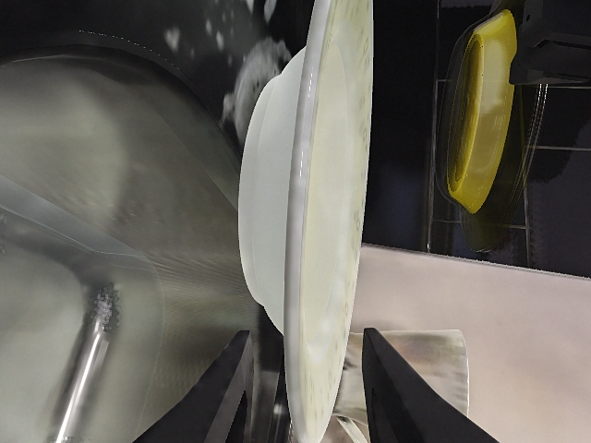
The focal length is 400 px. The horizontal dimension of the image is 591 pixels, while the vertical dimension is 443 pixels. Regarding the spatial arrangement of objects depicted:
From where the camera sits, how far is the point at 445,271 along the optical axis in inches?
15.59

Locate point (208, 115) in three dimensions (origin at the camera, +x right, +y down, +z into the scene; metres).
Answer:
(-0.026, -0.032, 0.121)

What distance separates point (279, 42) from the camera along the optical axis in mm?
179

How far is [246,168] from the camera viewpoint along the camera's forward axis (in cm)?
14.5

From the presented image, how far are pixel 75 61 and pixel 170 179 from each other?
8.5 cm

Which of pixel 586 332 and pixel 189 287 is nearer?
pixel 189 287

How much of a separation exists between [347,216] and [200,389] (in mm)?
199

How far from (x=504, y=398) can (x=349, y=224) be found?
9.27 inches

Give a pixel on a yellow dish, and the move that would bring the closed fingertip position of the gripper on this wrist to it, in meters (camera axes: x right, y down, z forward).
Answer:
(493, 127), offset (0.132, -0.098, 0.164)

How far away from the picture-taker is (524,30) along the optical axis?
16.3cm

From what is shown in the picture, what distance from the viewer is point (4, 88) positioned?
113 mm

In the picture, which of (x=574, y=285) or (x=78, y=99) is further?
(x=574, y=285)

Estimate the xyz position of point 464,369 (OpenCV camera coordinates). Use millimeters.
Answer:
(115, 101, 272)

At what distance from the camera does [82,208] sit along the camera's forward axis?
213mm

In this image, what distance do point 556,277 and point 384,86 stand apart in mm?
314

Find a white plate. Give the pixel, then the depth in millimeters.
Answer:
[312,252], 243 millimeters

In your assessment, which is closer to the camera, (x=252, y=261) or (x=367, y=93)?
(x=252, y=261)

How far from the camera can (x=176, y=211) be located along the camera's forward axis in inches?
8.02

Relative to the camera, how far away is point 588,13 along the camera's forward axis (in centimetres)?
15.3
